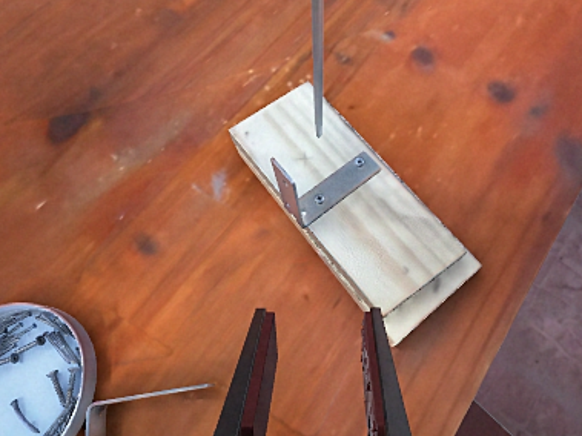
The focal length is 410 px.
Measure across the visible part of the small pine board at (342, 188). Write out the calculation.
True size ≈ 15.3 cm
Opposite edges: (272, 102), (423, 287)
Size in pixels = √((423 − 272)² + (287 − 102)²) = 239 px
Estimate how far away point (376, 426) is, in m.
0.101
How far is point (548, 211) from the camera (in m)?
0.279
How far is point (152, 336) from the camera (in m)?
0.246
